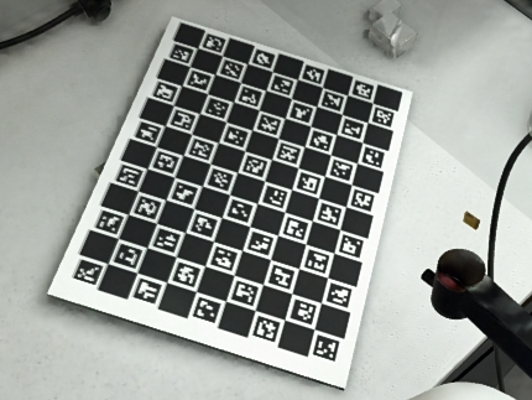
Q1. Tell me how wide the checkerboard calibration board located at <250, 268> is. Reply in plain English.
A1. roughly 292 millimetres

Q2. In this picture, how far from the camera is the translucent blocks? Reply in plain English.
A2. 1147 millimetres from the camera.

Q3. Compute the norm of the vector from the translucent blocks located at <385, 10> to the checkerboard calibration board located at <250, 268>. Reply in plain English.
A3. My estimate is 400 millimetres.

